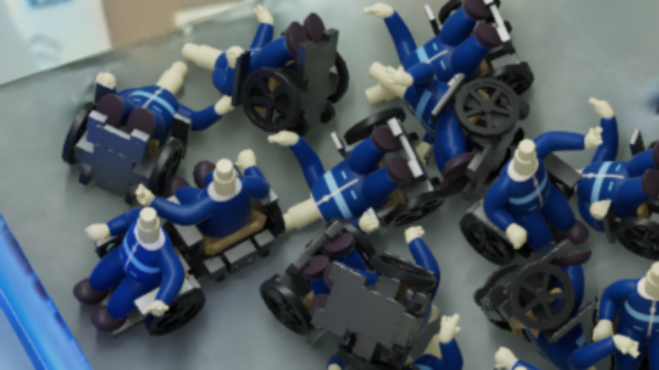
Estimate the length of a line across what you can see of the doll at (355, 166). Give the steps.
Actual size ≈ 4.4 cm
Endpoints: (348, 129), (370, 234)
Size in the image = √((370 − 348)² + (234 − 129)²) = 107 px
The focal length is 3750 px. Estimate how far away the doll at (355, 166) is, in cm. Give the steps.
Depth = focal length × actual size ÷ size in the image = 3750 × 4.4 ÷ 107 = 154.2 cm
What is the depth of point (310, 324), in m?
1.42
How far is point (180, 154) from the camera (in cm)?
145.3
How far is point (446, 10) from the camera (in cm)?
148.3
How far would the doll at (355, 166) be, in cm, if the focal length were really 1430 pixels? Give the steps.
Depth = focal length × actual size ÷ size in the image = 1430 × 4.4 ÷ 107 = 58.8 cm
